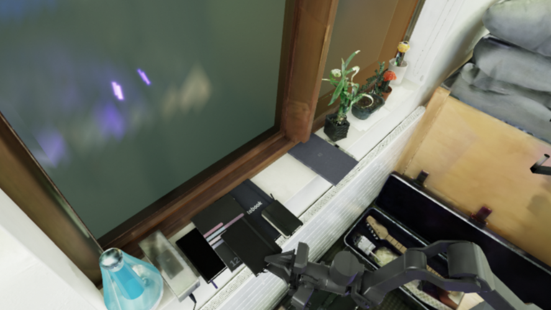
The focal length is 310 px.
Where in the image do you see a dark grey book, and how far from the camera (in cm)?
(332, 161), 106.5 cm

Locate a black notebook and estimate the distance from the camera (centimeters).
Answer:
(221, 212), 87.9 centimeters

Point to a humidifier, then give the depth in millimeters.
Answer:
(123, 272), 590 millimeters

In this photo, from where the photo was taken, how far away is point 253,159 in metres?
1.059

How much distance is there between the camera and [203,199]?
3.075 ft

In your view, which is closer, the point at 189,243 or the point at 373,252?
the point at 189,243

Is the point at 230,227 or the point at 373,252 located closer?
the point at 230,227

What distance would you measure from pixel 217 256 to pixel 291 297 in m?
1.171

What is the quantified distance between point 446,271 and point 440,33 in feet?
4.698

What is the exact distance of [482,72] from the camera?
60.93 inches

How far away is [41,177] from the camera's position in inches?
19.25

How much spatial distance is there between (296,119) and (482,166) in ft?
3.792

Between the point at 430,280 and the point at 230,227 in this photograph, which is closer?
the point at 430,280

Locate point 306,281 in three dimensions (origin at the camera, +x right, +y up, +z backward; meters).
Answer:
(0.072, -0.295, -0.728)

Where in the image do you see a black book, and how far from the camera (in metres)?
(247, 233), 0.826 metres

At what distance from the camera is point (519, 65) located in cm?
143.3

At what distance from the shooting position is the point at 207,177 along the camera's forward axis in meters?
0.946

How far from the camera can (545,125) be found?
1.384 metres

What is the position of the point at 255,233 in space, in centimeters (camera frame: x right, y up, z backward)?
(-5.3, -20.8, -82.6)

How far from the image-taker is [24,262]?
1.235 feet

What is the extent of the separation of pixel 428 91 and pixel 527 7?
0.513 meters
